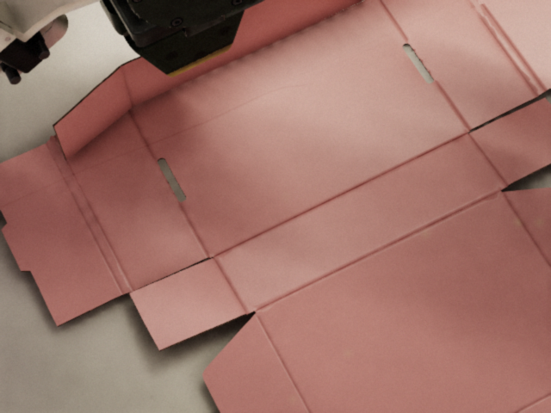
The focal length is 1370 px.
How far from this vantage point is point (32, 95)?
72.6cm

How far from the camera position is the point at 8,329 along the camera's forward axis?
667 mm

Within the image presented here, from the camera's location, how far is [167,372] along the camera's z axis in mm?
654

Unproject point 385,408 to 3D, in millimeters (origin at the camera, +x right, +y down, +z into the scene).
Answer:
(51, 94, 638)

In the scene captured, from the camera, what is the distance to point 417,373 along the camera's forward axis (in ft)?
2.116

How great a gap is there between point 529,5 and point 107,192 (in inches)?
9.72

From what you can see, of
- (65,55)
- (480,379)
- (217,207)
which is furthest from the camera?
(65,55)

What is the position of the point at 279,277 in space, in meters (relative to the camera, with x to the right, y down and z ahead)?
(0.002, 0.035, 0.667)

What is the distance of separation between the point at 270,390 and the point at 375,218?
0.103 m

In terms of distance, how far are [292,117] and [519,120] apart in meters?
0.117

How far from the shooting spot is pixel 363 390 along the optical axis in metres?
0.642

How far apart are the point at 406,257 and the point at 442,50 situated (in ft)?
0.412

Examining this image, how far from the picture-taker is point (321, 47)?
731mm

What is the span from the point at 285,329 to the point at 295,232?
0.053 meters

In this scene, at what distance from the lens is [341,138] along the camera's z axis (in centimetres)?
70.6

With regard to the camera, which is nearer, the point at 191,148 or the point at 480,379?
the point at 480,379

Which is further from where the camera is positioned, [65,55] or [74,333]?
[65,55]

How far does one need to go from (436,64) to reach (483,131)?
0.047 meters

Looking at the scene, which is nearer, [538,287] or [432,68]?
[538,287]

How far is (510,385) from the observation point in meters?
0.643

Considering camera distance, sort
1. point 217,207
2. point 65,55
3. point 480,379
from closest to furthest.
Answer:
point 480,379 < point 217,207 < point 65,55

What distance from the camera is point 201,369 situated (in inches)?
25.75

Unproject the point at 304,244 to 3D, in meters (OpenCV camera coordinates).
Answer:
(0.014, 0.019, 0.676)
